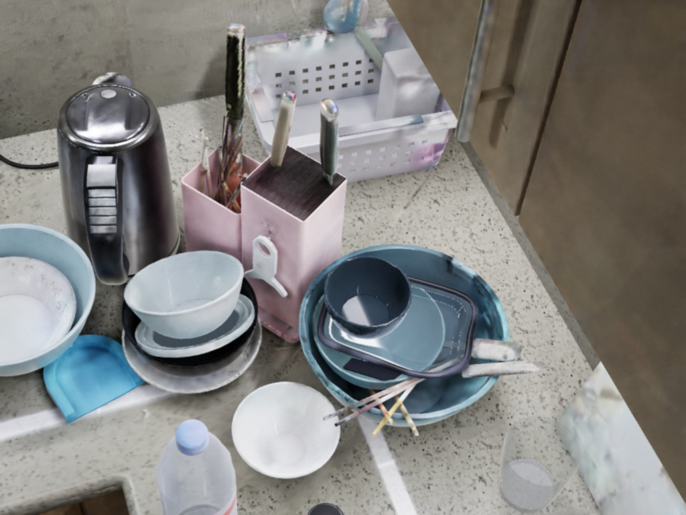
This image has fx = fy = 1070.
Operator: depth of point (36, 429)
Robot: The z-distance from the camera to point (36, 429) is 1.32 meters.
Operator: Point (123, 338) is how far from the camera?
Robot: Measured from the camera, point (123, 338) is 1.37 meters away.
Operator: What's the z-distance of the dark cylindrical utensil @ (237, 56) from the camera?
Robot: From the viewpoint of this photo, the dark cylindrical utensil @ (237, 56) is 1.34 meters away.
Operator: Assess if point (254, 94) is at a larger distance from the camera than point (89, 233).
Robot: Yes
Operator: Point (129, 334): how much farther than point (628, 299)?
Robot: With point (628, 299) set to zero depth, point (129, 334) sits at 0.65 meters.
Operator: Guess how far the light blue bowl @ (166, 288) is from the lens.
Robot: The estimated depth of the light blue bowl @ (166, 288) from the camera is 1.39 meters.
